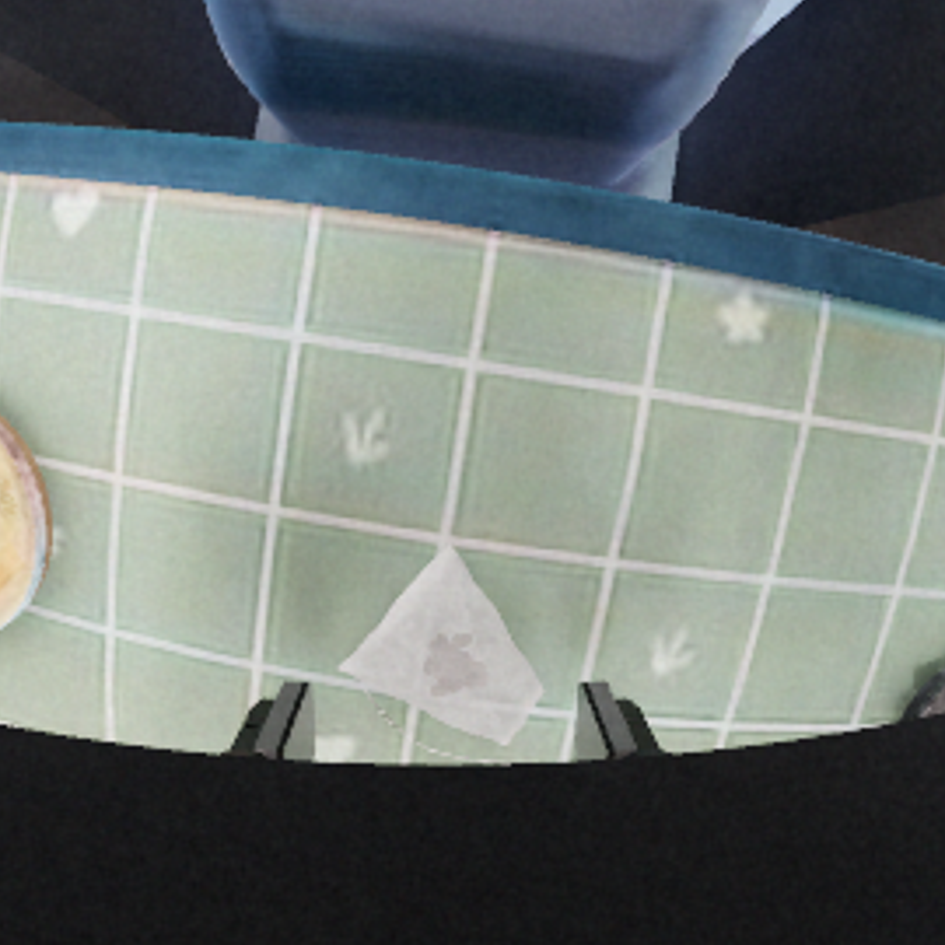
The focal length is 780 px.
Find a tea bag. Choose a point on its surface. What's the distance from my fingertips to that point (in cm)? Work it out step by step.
Where the fingertips would meet: pixel (445, 716), depth ≈ 18.6 cm
Tea bag: pixel (484, 694), depth ≈ 20.0 cm
Ahead = object depth - fingertip depth = 20.0 - 18.6 = 1.4 cm
Right of the fingertips ≈ 1.1 cm
Down from the fingertips ≈ 0.0 cm
Total distance = √(ahead² + right² + down²) = √(1.4² + 1.1² + 0.0²) = 1.8 cm
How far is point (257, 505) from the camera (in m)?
0.22
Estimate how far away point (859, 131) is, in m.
0.30
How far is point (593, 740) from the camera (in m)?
0.16
